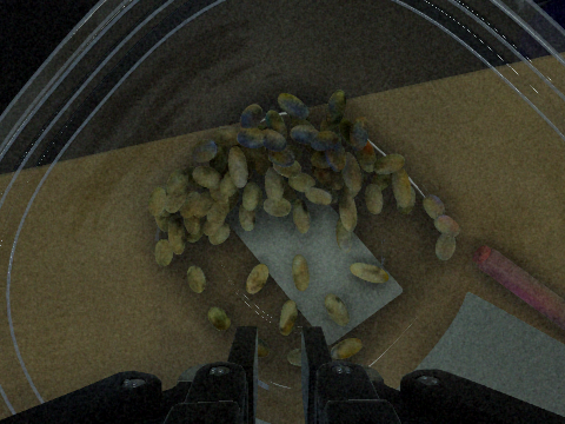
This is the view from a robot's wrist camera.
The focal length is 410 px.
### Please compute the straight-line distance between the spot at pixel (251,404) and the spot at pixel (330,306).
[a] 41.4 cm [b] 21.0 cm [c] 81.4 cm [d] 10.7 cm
[d]

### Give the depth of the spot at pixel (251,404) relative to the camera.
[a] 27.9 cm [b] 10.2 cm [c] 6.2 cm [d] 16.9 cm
[b]

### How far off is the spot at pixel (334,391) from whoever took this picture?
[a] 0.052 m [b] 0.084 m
[b]

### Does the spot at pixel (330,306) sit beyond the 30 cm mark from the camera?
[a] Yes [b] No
[b]

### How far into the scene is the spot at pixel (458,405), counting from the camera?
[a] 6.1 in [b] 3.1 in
[b]

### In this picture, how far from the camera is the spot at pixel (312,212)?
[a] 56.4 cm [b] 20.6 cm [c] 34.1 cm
[b]

